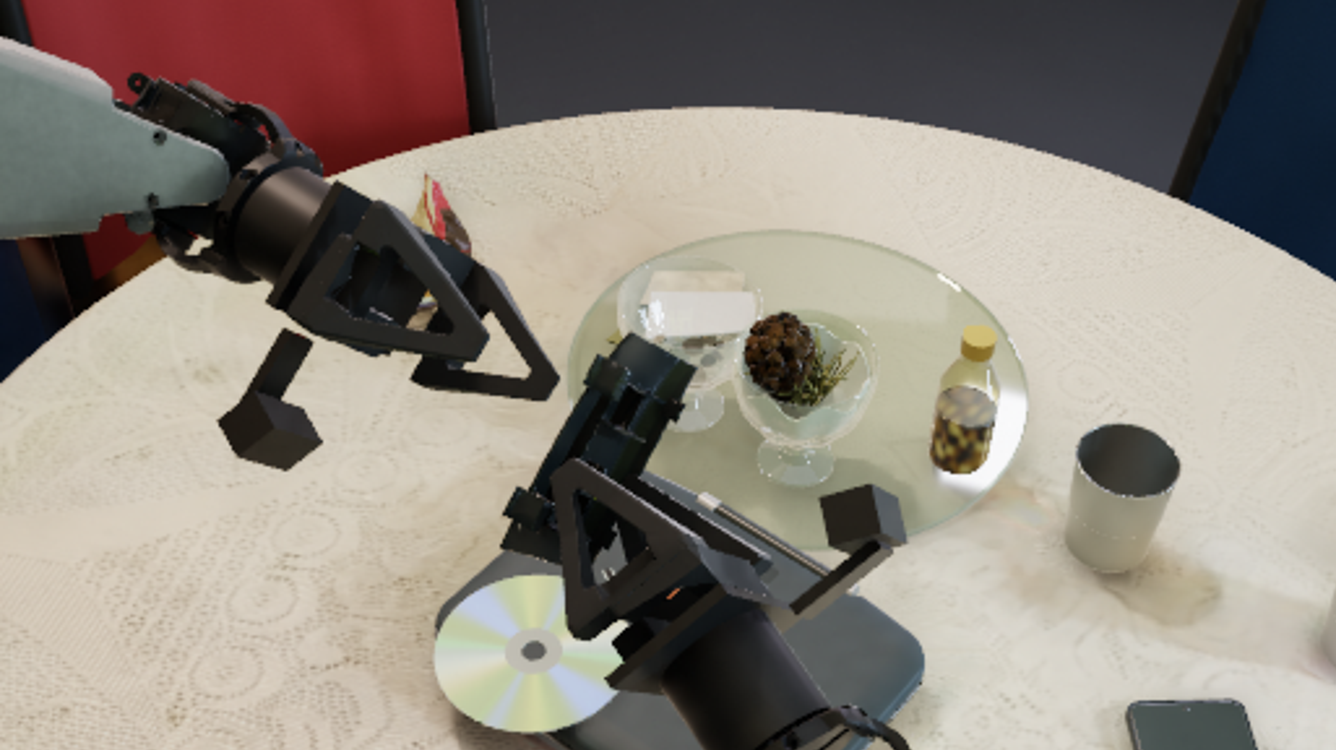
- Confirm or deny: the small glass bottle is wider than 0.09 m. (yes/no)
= No
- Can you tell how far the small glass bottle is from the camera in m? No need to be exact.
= 1.3
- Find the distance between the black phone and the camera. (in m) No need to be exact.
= 1.2
